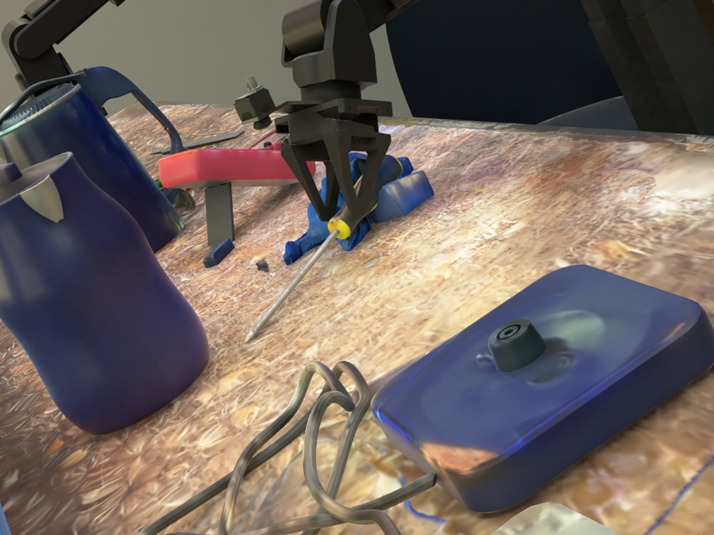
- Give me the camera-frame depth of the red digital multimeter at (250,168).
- 149cm
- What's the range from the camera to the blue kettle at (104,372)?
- 109cm
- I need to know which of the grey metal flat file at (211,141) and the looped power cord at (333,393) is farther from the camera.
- the grey metal flat file
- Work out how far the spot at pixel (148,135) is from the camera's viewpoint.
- 253cm
